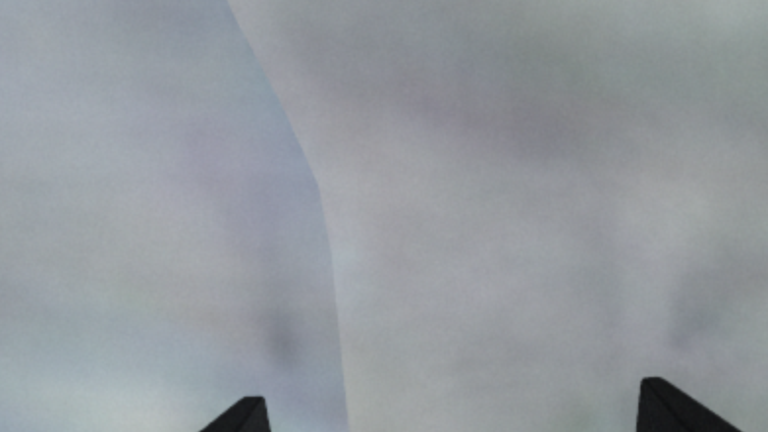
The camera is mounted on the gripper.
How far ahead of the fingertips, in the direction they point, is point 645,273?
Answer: Approx. 1.1 cm.
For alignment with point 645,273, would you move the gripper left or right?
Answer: Right, that's it.
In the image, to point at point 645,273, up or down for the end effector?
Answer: The answer is up.
